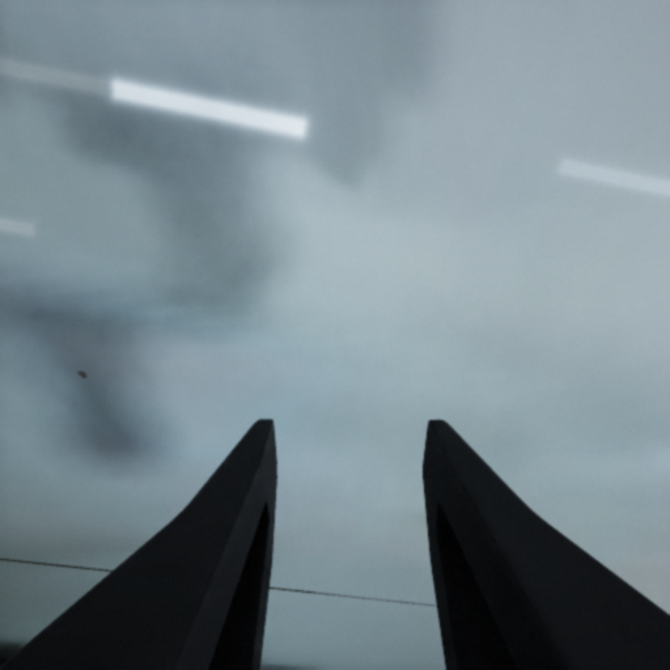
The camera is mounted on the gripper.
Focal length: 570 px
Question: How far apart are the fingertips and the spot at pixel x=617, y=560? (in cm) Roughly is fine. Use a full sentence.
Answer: The spot at pixel x=617, y=560 is located 22 cm from the end effector's fingertips.

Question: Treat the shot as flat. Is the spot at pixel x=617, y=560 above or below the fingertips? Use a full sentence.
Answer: The spot at pixel x=617, y=560 appears below the fingertips in the shot.

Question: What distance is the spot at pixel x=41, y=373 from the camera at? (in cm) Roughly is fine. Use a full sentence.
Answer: Seen from the camera, the spot at pixel x=41, y=373 lies at a depth of 19 cm.

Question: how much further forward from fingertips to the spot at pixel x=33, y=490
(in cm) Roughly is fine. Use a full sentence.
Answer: Along the tool axis, the spot at pixel x=33, y=490 sits beyond the tool tip by 8 cm.

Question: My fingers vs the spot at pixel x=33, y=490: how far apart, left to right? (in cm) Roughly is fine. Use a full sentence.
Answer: The left/right gap between the gripper fingers and the spot at pixel x=33, y=490 measures 13 cm to the left.

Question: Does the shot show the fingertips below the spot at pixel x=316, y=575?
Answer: No.

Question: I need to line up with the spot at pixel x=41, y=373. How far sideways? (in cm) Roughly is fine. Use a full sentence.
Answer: The off-center distance of the spot at pixel x=41, y=373 from the gripper centerline is 10 cm to the left.

